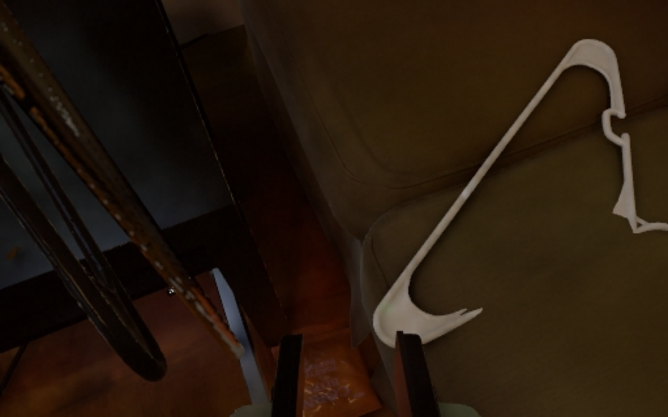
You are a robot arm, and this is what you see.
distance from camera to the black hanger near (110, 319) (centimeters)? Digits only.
14.4

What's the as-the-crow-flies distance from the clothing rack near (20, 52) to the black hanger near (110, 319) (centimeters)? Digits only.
15.6

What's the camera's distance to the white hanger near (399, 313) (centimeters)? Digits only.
37.2

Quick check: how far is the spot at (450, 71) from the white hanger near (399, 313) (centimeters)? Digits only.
26.6

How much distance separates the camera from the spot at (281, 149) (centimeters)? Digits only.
104.8

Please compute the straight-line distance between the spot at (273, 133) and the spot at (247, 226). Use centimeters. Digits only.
61.9

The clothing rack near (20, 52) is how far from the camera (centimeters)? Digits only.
22.2

